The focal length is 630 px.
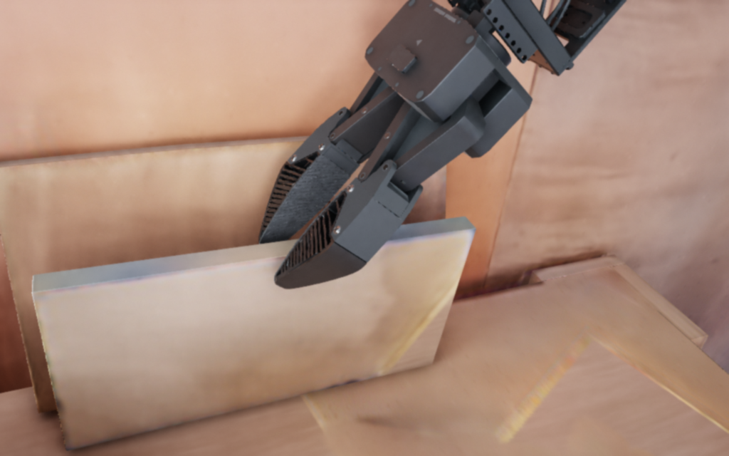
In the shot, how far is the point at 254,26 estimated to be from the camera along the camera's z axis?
382 millimetres

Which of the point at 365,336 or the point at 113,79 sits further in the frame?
the point at 365,336

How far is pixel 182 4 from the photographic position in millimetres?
360

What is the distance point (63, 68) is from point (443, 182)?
0.853 feet

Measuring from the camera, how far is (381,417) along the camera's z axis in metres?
0.43

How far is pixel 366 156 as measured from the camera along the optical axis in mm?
380

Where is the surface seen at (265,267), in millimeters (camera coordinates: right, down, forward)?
(-58, 23, 367)

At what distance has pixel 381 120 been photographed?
36.3 centimetres

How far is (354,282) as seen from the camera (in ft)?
1.31

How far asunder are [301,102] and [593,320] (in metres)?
0.31

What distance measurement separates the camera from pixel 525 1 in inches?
12.44

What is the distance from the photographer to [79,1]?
0.34 metres

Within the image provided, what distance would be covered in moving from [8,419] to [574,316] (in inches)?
17.17

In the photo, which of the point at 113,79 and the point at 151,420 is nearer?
the point at 113,79

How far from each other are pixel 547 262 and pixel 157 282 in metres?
0.40

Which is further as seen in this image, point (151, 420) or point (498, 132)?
point (151, 420)

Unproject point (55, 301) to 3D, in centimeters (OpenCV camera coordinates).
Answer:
(-16.2, 3.9, 32.8)

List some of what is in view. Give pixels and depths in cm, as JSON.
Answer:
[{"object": "wooden offcut", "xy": [236, 332], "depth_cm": 38.7}]
